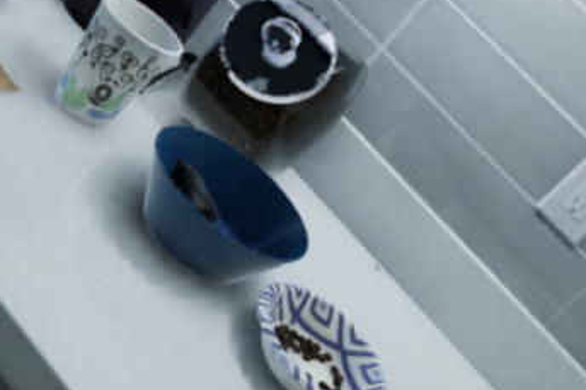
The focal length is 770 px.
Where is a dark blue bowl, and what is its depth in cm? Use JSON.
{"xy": [249, 223], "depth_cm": 78.7}
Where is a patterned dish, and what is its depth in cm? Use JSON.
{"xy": [298, 310], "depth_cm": 73.4}
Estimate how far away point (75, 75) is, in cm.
72.4
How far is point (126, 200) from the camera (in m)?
0.704
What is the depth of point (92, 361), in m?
0.523
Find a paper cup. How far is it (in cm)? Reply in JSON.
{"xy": [116, 53], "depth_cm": 70.3}
